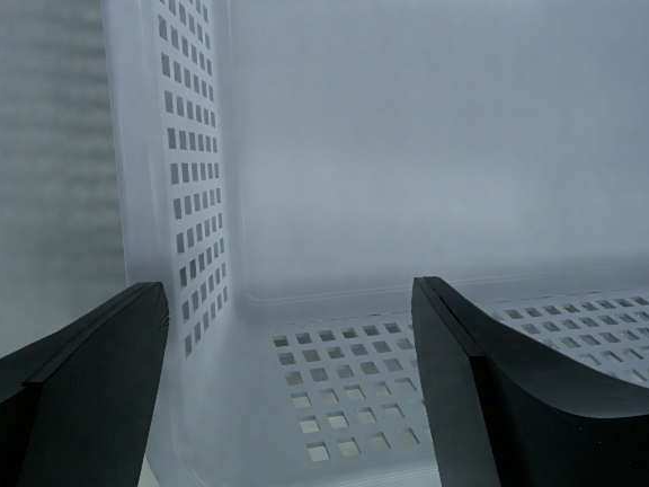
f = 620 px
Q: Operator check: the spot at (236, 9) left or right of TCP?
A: left
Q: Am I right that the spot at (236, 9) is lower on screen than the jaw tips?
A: no
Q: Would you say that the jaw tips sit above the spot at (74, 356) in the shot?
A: yes
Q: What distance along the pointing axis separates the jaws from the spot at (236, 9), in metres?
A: 0.166
